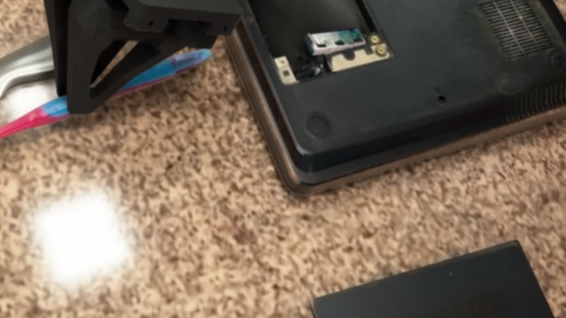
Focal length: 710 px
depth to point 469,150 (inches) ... 18.8
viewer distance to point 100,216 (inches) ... 15.5
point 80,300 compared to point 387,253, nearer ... point 80,300
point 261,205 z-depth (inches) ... 16.6
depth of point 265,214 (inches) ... 16.6
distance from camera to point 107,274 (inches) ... 15.1
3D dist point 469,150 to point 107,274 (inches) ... 9.7
